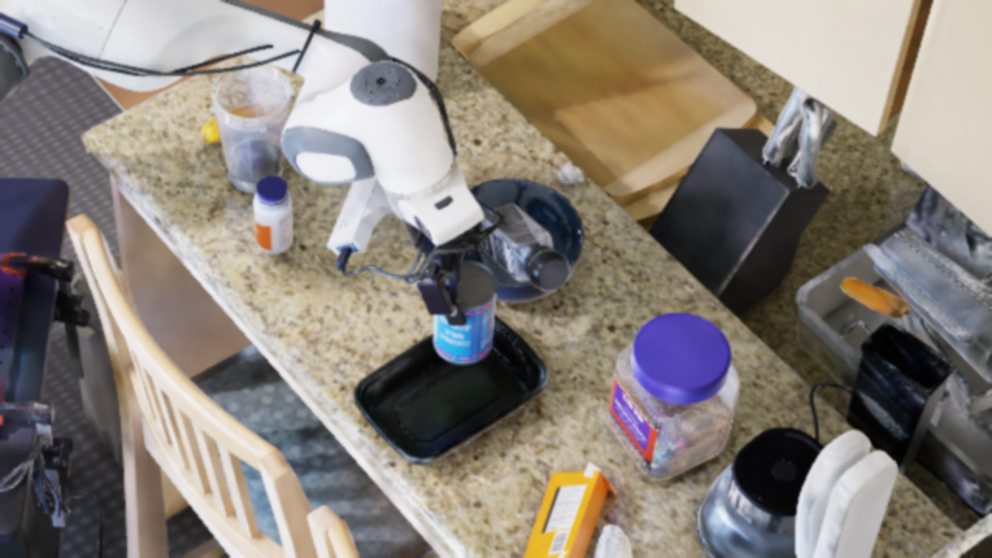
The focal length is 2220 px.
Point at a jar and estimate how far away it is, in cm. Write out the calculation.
Position in the image: (659, 436)
Endpoints: (609, 404), (729, 429)
Size in pixels = √((729 - 609)² + (429 - 404)²) = 123 px
Real size ≈ 14.7 cm
Depth = focal length × real size / size in pixels = 2220 × 14.7 / 123 = 265.3 cm
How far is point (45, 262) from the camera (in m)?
3.058
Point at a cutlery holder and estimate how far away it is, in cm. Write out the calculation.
Position in the image: (892, 374)
Endpoints: (855, 377), (933, 413)
Size in pixels = √((933 - 855)² + (413 - 377)²) = 86 px
Real size ≈ 10.4 cm
Depth = focal length × real size / size in pixels = 2220 × 10.4 / 86 = 268.5 cm
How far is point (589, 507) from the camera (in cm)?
259.5
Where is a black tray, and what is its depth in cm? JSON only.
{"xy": [448, 417], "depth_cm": 270.5}
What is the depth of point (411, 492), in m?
2.645
